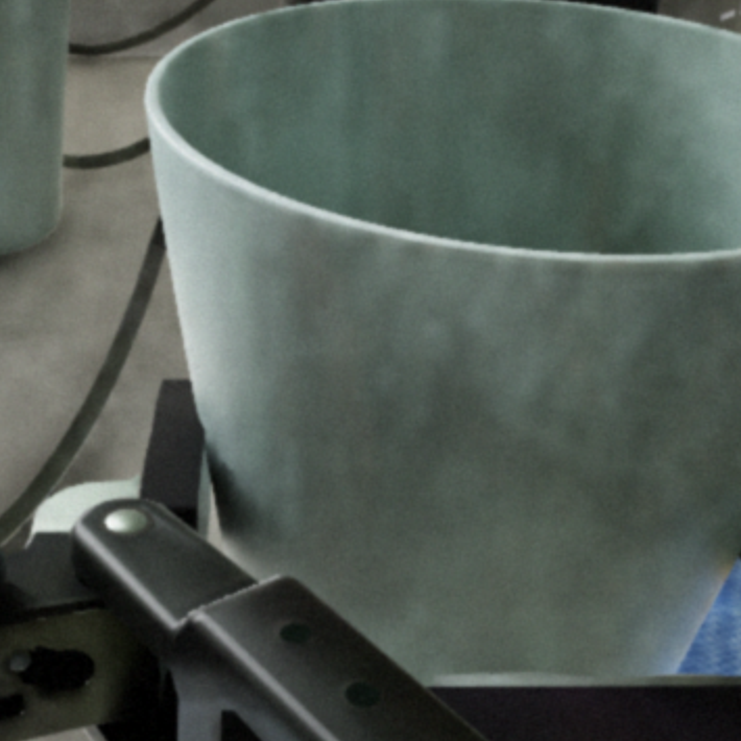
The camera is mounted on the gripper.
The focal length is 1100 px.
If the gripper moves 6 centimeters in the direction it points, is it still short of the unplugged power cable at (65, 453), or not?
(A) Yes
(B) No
A
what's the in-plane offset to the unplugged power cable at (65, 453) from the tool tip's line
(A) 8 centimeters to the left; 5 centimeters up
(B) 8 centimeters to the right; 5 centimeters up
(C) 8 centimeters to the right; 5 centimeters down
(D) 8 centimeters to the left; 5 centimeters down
D
